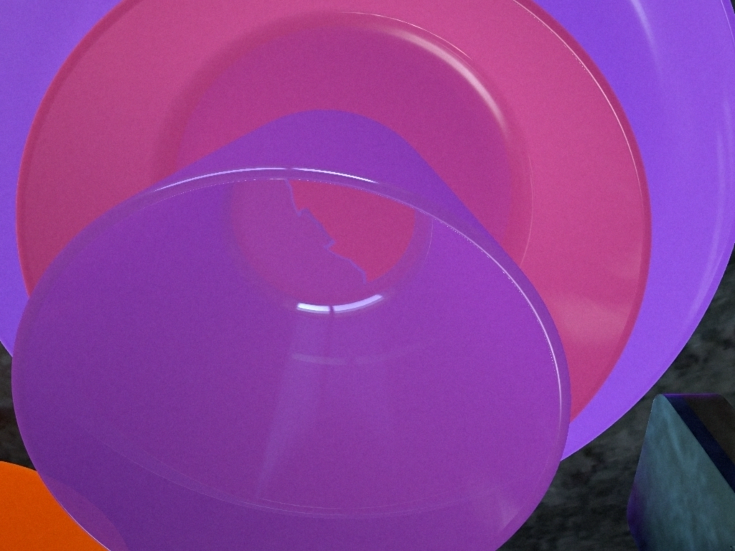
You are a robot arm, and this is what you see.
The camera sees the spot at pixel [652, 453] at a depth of 7.5 centimeters.
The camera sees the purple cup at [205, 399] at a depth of 12.7 centimeters.
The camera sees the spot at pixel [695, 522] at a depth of 6.6 centimeters.
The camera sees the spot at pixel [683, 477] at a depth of 6.8 centimeters.
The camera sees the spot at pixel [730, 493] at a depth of 5.9 centimeters.
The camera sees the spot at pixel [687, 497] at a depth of 6.7 centimeters.
